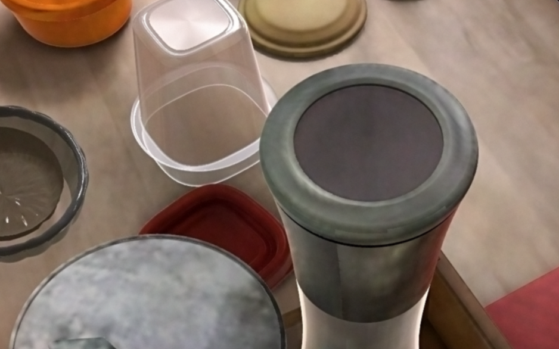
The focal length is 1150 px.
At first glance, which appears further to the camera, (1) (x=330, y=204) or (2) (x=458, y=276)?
(2) (x=458, y=276)

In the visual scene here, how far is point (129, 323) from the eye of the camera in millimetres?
357

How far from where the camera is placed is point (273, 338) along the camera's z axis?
13.87 inches

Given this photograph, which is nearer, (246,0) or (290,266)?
(290,266)

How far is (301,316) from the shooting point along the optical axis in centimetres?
47.1

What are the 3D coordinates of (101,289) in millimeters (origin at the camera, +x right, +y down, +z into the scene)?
(-57, 36, 366)

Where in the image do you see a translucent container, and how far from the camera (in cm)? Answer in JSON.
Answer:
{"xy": [196, 39], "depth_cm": 53.9}

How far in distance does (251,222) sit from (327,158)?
233 mm

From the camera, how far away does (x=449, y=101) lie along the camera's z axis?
0.341 meters

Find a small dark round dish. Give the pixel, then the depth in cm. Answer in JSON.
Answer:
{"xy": [19, 143], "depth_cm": 59.3}

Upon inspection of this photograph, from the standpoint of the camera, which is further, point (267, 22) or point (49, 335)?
point (267, 22)

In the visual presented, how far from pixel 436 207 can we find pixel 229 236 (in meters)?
0.251

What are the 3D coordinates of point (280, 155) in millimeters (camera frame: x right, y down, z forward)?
(0, -5, 331)

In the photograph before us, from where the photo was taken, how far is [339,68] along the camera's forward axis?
0.353 metres

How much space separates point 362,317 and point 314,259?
0.033 meters

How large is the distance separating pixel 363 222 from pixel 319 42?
1.104 ft

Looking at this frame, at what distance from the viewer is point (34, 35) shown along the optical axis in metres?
0.652

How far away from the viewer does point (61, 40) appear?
0.645 metres

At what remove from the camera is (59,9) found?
0.622m
